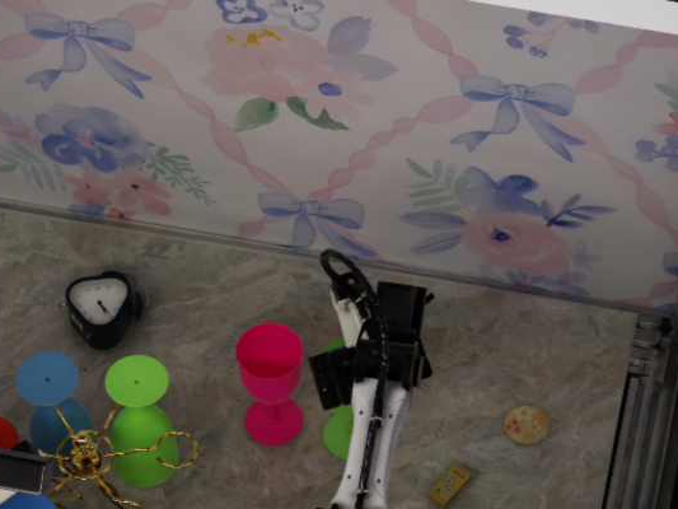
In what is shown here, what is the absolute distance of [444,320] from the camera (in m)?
3.97

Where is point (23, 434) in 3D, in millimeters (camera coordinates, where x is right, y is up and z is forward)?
(-405, -231, 3883)

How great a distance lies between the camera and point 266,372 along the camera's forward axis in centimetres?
383.3

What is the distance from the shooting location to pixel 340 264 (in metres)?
4.03

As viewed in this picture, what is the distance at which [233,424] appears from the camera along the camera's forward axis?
3.89 m

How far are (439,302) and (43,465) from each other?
1.28 metres

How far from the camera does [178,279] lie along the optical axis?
4.02 meters

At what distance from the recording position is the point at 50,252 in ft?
13.27

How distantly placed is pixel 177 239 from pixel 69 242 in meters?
0.14

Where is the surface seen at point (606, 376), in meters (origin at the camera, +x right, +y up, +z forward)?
(0.346, -0.157, 3.918)

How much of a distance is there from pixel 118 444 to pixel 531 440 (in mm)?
559

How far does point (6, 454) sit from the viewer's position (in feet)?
9.13

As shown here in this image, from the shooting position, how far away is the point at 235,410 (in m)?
3.90

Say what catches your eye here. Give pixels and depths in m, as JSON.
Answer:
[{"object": "dark teal alarm clock", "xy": [106, 312], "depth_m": 3.931}, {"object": "gold wine glass rack", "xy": [80, 460], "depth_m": 3.512}, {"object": "pink wine glass", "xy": [270, 351], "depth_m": 3.819}]

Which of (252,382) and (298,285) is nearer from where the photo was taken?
(252,382)

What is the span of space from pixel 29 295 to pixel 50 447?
1.362 ft
